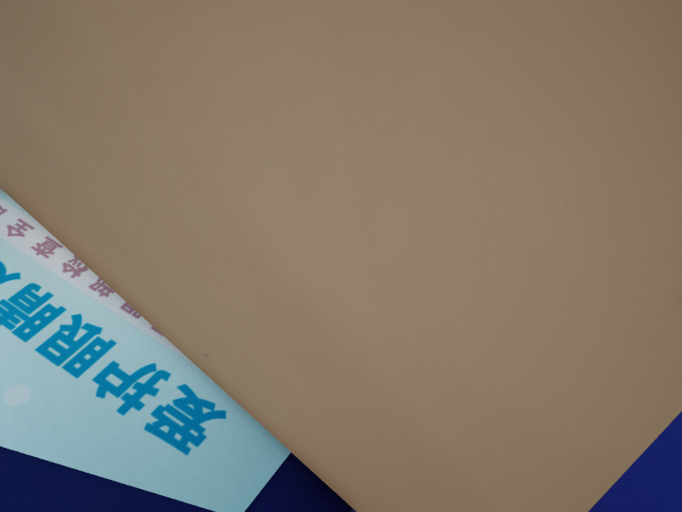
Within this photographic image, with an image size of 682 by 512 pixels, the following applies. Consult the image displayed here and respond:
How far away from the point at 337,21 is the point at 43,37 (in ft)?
0.97

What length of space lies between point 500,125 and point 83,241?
0.48 m

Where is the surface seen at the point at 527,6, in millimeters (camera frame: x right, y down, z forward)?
(68, -91, 262)

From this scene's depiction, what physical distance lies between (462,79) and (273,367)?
0.30 meters

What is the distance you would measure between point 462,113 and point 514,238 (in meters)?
0.06

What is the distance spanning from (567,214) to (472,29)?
0.275ft

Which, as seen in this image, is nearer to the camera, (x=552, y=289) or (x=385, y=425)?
(x=552, y=289)

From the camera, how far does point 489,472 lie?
41.8 centimetres

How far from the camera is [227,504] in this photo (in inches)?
21.66

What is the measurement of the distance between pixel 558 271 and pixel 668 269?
4.8cm

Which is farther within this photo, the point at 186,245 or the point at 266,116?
the point at 186,245

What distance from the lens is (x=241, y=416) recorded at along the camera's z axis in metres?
0.60

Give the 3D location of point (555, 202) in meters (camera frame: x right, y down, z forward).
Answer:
(0.088, -0.022, 0.296)

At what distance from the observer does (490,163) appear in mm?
308

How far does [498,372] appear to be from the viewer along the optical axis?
37.0 centimetres

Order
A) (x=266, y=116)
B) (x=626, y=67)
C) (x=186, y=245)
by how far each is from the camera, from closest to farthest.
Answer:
(x=626, y=67), (x=266, y=116), (x=186, y=245)

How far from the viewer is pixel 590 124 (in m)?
0.27

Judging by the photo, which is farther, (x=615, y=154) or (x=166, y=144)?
(x=166, y=144)

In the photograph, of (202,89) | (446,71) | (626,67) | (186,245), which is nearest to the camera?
(626,67)

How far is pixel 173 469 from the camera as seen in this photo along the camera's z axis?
0.56 metres

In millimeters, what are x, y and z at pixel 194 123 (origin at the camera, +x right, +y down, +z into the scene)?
(-91, -82, 446)

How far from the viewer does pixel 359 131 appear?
35.2 cm

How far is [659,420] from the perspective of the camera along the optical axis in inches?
12.40
